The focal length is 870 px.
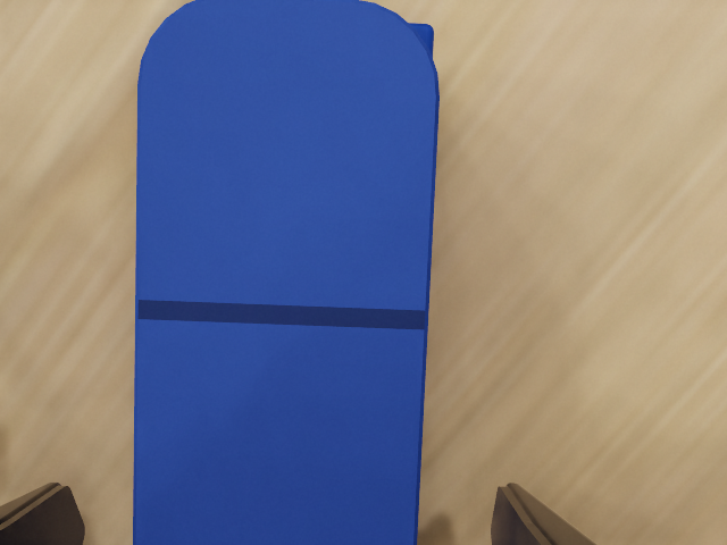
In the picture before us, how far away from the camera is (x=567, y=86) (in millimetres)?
139

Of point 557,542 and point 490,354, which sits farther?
point 490,354

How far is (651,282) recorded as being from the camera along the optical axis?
143 mm

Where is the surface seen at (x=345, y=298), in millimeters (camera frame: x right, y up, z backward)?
(-2, -2, -84)

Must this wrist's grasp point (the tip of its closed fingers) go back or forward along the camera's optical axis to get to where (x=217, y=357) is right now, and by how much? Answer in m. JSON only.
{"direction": "back", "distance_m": 0.036}

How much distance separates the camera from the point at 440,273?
14.3 centimetres

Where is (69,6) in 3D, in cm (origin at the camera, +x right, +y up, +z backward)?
(-4.6, 4.2, -13.6)

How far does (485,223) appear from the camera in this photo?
142 mm

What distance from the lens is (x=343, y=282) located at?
8.4 centimetres

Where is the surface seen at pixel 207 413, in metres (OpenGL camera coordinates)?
(-0.015, -0.014, -0.086)

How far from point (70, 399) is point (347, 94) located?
3.40 inches

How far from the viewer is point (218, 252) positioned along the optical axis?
0.275ft

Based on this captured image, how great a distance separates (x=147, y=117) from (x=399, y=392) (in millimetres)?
36

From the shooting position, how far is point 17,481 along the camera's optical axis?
14.5 centimetres

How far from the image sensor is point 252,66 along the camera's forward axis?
82 millimetres

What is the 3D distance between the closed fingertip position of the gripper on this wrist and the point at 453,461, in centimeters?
3.7

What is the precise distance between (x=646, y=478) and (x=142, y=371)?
97 millimetres

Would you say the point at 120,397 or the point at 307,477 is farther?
the point at 120,397

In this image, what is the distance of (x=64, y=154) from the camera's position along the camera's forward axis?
139 millimetres

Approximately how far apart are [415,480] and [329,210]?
2.8cm

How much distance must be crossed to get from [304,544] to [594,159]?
8.3 cm

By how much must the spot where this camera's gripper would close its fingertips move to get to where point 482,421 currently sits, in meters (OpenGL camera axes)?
(0.031, 0.007, -0.025)

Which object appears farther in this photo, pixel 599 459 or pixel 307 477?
pixel 599 459

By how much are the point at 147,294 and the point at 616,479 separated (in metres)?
0.096

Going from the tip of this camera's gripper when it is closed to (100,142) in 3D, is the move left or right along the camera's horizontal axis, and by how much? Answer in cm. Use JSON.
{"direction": "left", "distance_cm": 3.1}
